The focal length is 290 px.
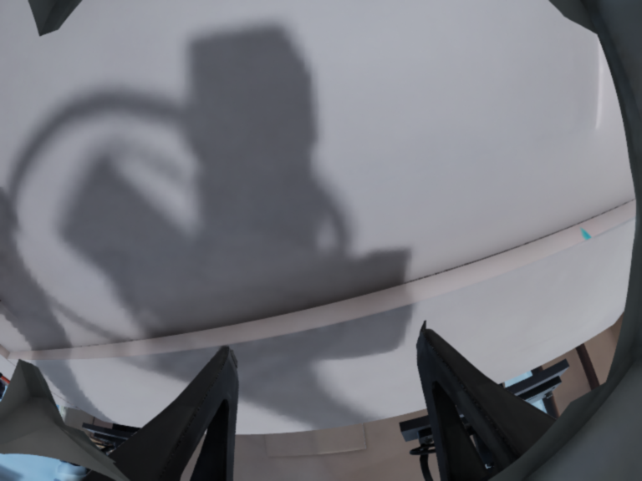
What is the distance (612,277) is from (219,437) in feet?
0.88

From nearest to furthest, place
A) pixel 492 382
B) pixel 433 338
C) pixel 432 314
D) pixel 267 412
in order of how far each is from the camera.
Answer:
pixel 492 382, pixel 433 338, pixel 432 314, pixel 267 412

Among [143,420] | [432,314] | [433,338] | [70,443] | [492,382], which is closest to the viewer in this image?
[70,443]

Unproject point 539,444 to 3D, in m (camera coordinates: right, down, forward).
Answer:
(0.012, 0.011, 0.009)

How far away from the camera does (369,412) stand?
0.23 metres

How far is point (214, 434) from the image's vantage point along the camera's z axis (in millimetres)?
79

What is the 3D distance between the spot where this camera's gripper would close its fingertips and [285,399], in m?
0.12

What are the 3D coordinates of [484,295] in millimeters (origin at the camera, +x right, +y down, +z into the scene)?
(81, 27, 125)

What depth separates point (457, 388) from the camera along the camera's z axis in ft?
0.22

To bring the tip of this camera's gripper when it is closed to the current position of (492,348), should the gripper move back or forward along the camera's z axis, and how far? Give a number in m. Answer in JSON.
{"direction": "forward", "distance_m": 0.068}

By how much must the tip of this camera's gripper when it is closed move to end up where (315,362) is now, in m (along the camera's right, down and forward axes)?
(-0.005, 0.028, 0.052)

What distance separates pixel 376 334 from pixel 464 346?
0.07 metres

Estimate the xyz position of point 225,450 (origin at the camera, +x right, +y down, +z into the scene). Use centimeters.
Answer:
(-3.2, 7.1, 7.5)

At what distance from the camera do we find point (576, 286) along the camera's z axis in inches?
5.30

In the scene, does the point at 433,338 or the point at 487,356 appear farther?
the point at 487,356

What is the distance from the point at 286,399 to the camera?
190 millimetres

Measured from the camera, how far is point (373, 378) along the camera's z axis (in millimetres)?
174

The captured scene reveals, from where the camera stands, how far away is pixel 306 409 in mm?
209

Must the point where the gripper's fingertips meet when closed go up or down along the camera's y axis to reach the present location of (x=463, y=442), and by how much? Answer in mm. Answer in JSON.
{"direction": "down", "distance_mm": 29}

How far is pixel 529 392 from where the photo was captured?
0.25m

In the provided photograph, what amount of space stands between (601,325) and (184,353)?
15.36 inches

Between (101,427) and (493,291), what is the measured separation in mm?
650

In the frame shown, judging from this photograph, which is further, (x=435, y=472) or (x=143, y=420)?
(x=435, y=472)

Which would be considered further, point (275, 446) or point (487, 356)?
point (275, 446)

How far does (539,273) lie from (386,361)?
3.97 inches

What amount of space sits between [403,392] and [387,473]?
923 mm

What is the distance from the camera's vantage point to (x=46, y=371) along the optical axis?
0.19 meters
